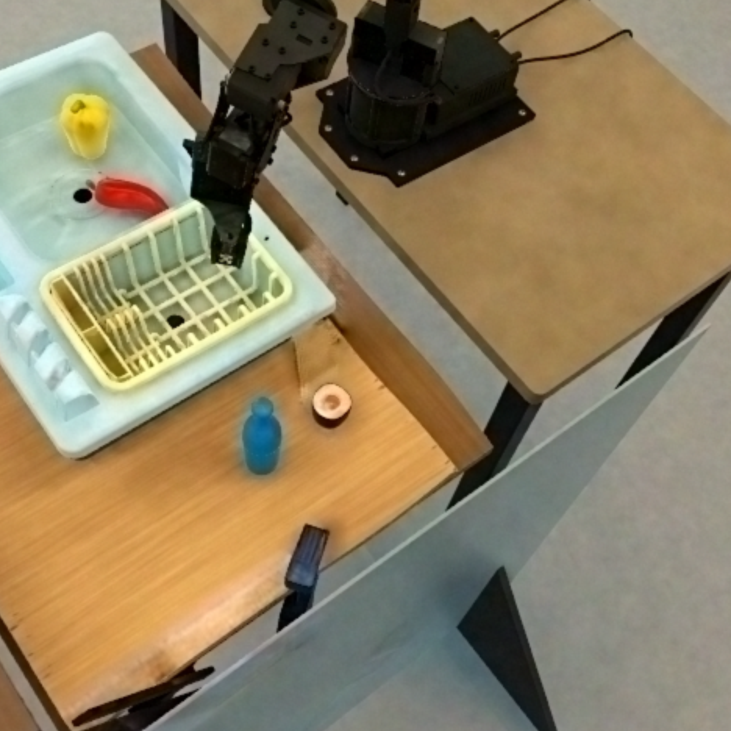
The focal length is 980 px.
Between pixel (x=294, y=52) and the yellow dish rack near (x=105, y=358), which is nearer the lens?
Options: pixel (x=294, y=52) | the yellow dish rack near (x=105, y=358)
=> pixel (x=294, y=52)
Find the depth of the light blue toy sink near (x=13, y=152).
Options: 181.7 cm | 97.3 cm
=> 97.3 cm
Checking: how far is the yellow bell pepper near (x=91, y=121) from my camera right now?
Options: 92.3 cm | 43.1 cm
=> 92.3 cm
